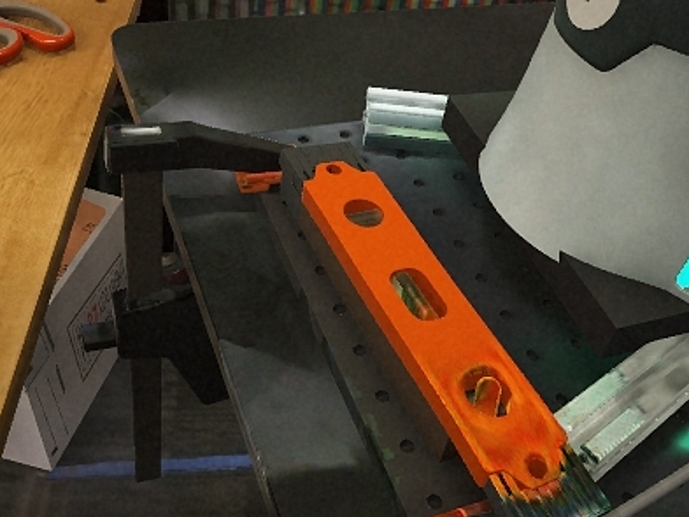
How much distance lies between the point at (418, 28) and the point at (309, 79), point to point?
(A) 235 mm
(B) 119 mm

(B) 119 mm

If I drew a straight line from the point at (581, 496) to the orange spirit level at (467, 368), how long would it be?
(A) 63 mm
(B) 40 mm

(A) 63 mm

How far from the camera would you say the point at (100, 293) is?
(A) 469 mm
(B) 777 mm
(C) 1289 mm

(C) 1289 mm

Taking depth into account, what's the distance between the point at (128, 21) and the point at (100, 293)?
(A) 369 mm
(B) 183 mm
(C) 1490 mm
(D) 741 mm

(D) 741 mm

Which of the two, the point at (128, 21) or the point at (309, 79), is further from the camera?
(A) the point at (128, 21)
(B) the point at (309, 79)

(A) the point at (128, 21)

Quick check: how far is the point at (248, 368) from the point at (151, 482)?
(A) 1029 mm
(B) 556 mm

(A) 1029 mm

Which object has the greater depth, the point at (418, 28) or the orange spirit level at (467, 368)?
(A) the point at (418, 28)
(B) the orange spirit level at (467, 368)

(A) the point at (418, 28)

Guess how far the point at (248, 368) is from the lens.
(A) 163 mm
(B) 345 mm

(B) 345 mm

